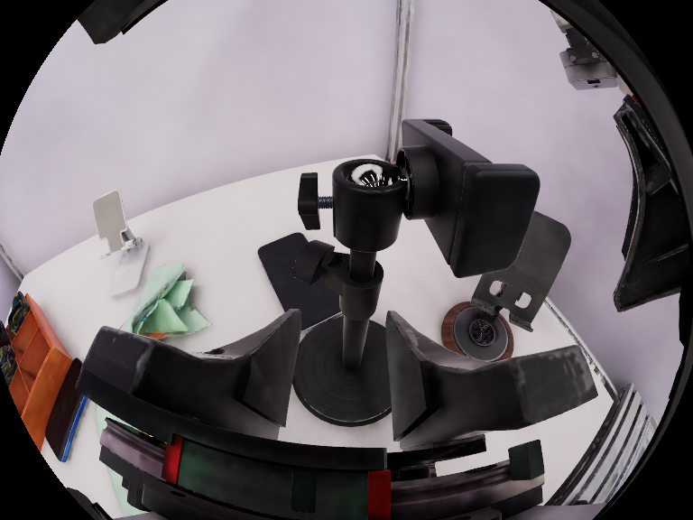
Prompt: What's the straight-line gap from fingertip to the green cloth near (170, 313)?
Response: about 21.3 centimetres

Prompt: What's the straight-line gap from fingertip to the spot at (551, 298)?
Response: about 39.7 centimetres

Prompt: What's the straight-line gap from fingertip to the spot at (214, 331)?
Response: about 19.1 centimetres

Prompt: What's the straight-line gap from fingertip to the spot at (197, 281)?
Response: about 25.6 centimetres

